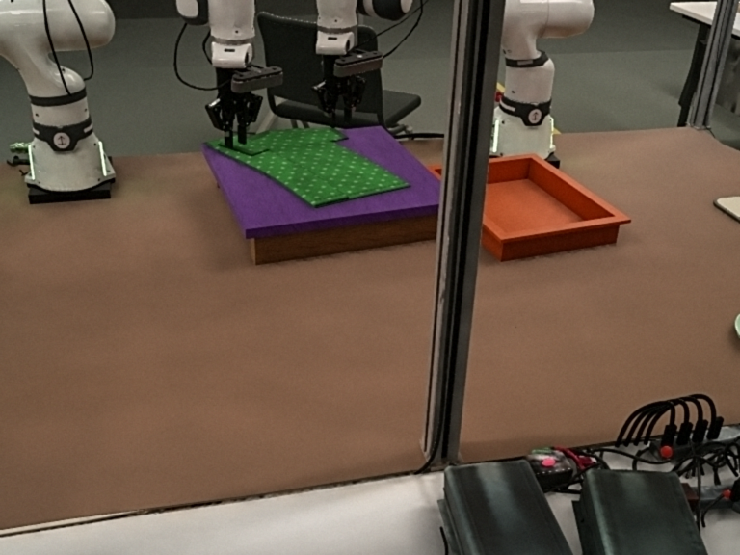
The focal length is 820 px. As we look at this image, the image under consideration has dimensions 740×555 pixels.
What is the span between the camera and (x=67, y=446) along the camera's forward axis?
1093 millimetres

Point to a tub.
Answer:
[554,207]

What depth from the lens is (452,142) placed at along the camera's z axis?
2.859 feet

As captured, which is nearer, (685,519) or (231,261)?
(685,519)

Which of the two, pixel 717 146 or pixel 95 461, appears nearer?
pixel 95 461

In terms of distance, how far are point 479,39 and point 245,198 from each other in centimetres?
85.7

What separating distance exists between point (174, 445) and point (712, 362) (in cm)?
84.1

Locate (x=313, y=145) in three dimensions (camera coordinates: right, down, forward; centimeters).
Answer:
(-12.7, -29.8, 183.7)

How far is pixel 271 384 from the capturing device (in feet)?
4.009

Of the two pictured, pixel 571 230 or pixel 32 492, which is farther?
pixel 571 230

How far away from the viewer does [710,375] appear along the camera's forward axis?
4.184ft

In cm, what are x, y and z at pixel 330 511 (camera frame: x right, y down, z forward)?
(-4.8, 29.0, 101.1)

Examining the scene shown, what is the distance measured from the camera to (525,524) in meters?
0.923

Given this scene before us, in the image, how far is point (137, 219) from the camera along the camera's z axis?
5.559 feet

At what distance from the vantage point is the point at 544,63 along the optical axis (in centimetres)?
187.0

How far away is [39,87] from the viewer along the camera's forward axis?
1637 millimetres

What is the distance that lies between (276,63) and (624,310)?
1.963 metres

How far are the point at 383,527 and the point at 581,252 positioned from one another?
82.7 centimetres
